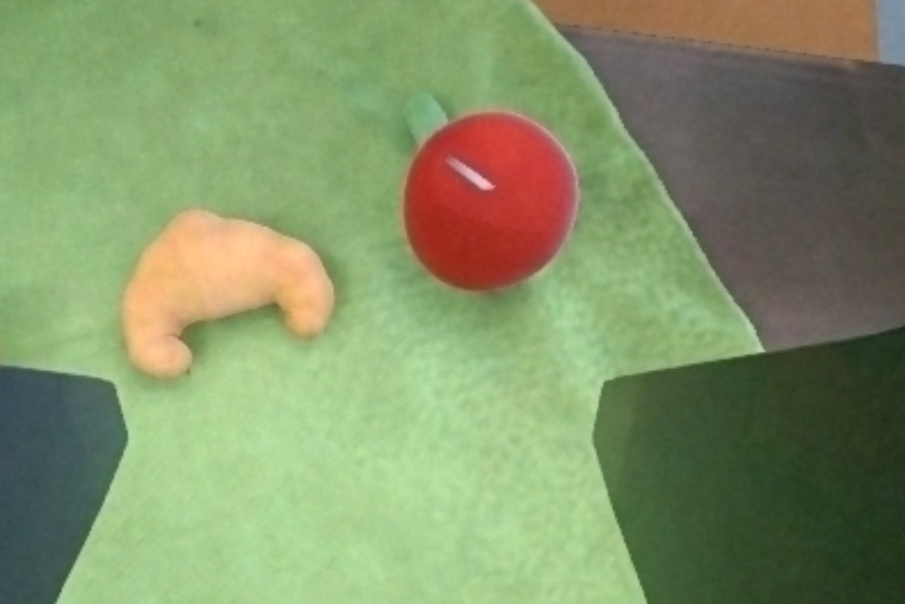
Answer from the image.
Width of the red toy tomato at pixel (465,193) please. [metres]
0.048 m wide.

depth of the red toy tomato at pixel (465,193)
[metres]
Roughly 0.204 m from the viewpoint.

